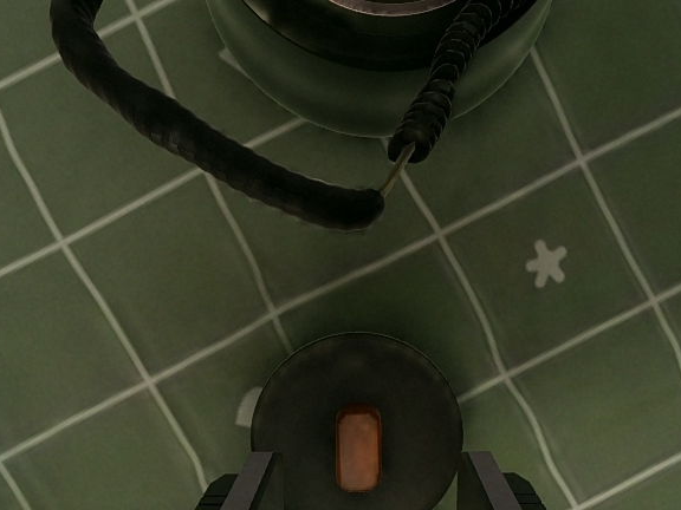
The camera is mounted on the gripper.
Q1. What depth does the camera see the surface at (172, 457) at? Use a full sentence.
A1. The surface at (172, 457) sits 20.2 centimeters from the camera.

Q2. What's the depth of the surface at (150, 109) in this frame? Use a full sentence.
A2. The surface at (150, 109) is at a depth of 11.1 centimeters.

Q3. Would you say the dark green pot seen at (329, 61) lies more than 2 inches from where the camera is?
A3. Yes.

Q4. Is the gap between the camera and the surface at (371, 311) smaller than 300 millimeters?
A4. Yes.

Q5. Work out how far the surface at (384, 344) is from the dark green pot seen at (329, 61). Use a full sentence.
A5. Going straight from the surface at (384, 344) to the dark green pot seen at (329, 61) covers 8.0 centimeters.

